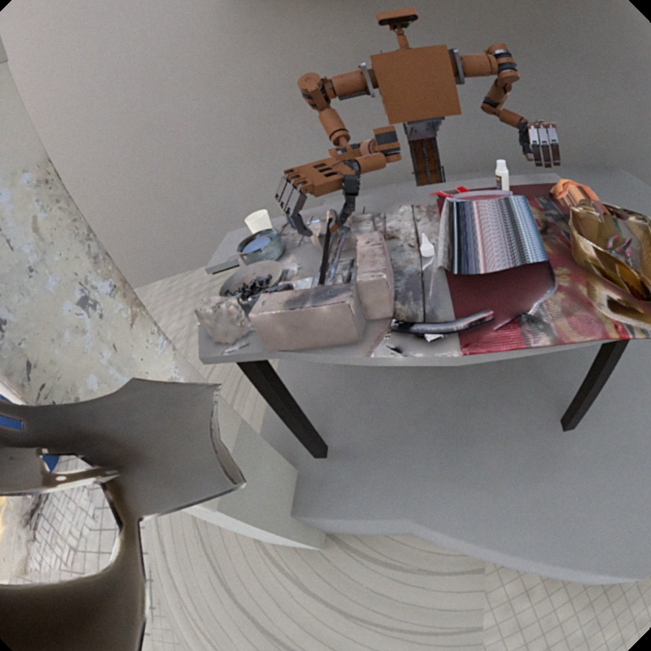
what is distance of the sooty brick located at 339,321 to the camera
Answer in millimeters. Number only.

612

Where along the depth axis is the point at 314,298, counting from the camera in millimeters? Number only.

616

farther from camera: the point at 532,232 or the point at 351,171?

point at 351,171

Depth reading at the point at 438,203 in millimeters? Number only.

1009

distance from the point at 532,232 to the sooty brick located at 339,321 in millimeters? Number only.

509

